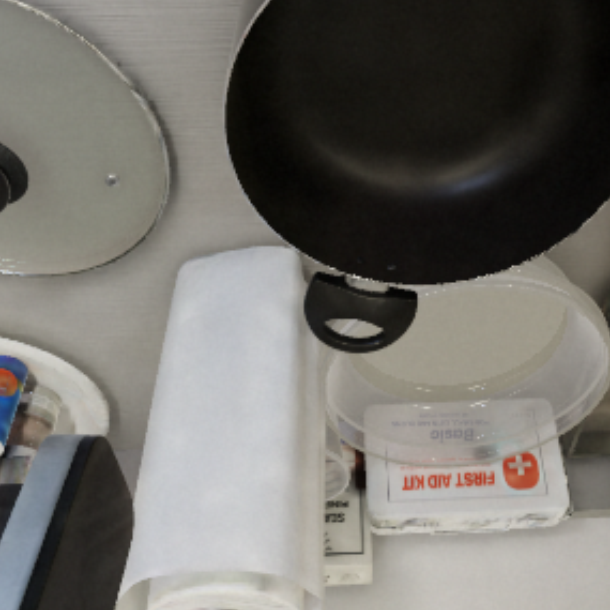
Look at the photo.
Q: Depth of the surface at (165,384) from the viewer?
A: 56.6 centimetres.
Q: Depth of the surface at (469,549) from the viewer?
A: 77.8 centimetres.
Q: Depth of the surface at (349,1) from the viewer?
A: 47.9 centimetres.
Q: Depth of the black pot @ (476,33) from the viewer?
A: 49.0 centimetres.
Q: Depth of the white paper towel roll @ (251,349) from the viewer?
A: 56.3 centimetres.
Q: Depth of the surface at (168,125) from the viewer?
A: 55.5 centimetres.
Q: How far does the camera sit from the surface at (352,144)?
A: 55.6 centimetres.
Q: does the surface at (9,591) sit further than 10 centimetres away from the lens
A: No.
